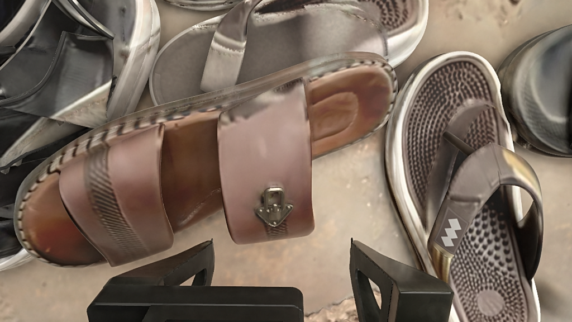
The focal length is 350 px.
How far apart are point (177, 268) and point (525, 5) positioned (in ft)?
1.212

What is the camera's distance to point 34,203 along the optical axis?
9.22 inches

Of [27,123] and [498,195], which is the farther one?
[498,195]

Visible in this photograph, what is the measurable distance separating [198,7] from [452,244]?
28.5 centimetres

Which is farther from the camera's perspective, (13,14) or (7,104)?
(13,14)

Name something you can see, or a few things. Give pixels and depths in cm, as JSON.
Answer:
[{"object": "brown sandal", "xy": [210, 159], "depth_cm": 26.1}]

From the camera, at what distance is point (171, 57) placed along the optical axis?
29.5 cm

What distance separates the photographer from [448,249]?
264mm

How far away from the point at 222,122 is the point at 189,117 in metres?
0.024

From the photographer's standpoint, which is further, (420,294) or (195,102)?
(195,102)

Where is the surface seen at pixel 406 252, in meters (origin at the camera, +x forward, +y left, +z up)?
(0.324, -0.112, -0.085)

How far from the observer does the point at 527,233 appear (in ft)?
0.941

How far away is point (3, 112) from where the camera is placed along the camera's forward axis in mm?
206

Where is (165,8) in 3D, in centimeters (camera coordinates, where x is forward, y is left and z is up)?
(31.3, 10.8, 13.6)

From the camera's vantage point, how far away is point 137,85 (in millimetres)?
283

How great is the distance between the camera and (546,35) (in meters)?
0.293

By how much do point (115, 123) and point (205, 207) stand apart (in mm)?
103

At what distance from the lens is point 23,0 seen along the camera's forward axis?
0.831 feet
